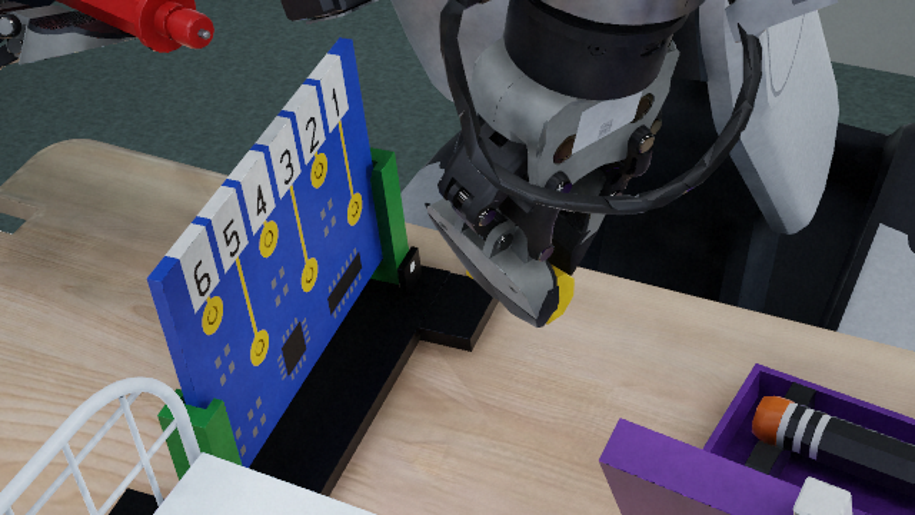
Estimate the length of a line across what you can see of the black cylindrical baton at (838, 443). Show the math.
Physical size ≈ 2.2 cm
Edges: (830, 466), (847, 420)
Apparent size = √((847 − 830)² + (466 − 420)²) = 49 px
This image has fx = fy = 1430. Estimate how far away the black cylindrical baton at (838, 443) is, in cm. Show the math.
Distance from the camera = focal length × physical size / apparent size = 1430 × 2.2 / 49 = 64.2 cm
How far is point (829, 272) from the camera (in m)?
1.42
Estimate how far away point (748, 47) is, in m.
0.47
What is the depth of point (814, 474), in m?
0.68
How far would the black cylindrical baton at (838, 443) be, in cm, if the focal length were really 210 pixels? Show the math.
Distance from the camera = focal length × physical size / apparent size = 210 × 2.2 / 49 = 9.4 cm
